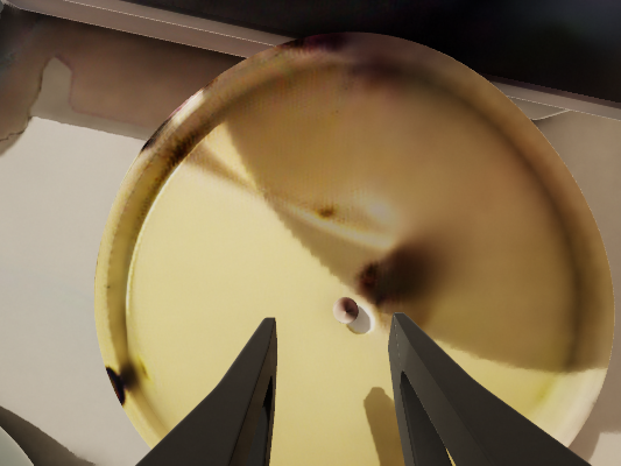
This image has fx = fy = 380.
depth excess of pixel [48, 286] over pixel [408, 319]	162mm
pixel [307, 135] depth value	154mm
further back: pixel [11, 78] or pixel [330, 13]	pixel [11, 78]
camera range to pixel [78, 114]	245mm
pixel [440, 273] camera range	156mm
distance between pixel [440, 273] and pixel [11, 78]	282mm
